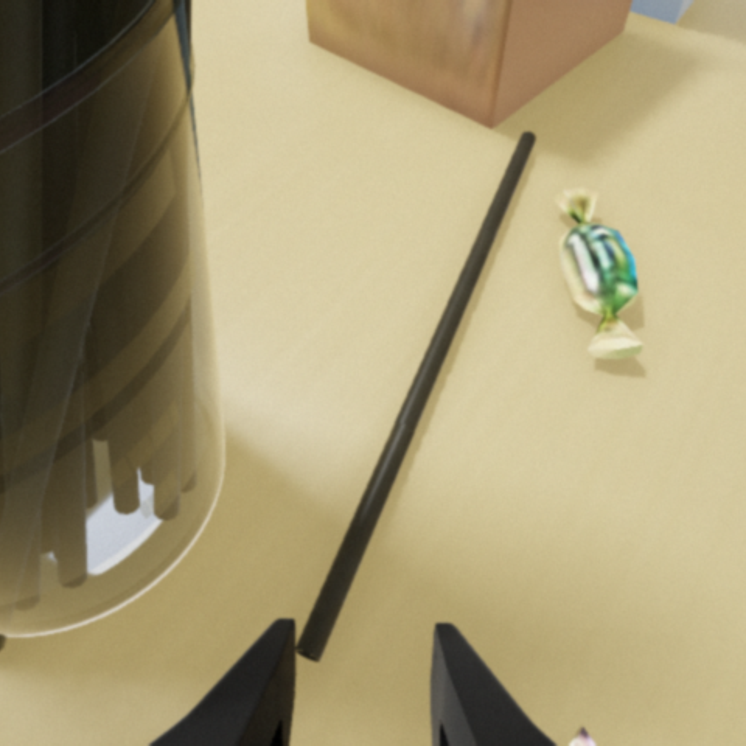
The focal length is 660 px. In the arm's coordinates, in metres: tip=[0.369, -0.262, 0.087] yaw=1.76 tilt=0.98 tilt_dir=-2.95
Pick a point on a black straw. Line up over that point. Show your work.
Black straw: pixel (381, 487)
Where the gripper would land: (364, 695)
Offset right in the image ≈ 0.002 m
Offset up in the image ≈ 0.044 m
Image right, in the arm's axes = (cos(yaw), sin(yaw)) = (cos(1.76), sin(1.76)) = (-0.188, 0.982)
Image up, in the arm's axes = (-sin(yaw), cos(yaw)) = (-0.982, -0.188)
Move = offset right × image right + offset up × image up = 0.002 × (-0.188, 0.982) + 0.044 × (-0.982, -0.188) = (-0.044, -0.006) m
Target = tip + move = (0.369, -0.262) + (-0.044, -0.006) = (0.325, -0.268) m
Distance to move = √((-0.044)² + (-0.006)²) = 0.044 m
Lined up to begin with (within 0.02 m)? 0.044 ≥ 0.02, so no
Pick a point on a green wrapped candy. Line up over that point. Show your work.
Green wrapped candy: pixel (603, 280)
Where the gripper would land: (364, 695)
Offset right in the image ≈ 0.067 m
Offset up in the image ≈ 0.110 m
Image right, in the arm's axes = (cos(yaw), sin(yaw)) = (cos(1.76), sin(1.76)) = (-0.188, 0.982)
Image up, in the arm's axes = (-sin(yaw), cos(yaw)) = (-0.982, -0.188)
Move = offset right × image right + offset up × image up = 0.067 × (-0.188, 0.982) + 0.110 × (-0.982, -0.188) = (-0.121, 0.045) m
Target = tip + move = (0.369, -0.262) + (-0.121, 0.045) = (0.248, -0.217) m
Distance to move = √((-0.121)² + 0.045²) = 0.129 m
Lined up to begin with (within 0.02 m)? 0.129 ≥ 0.02, so no
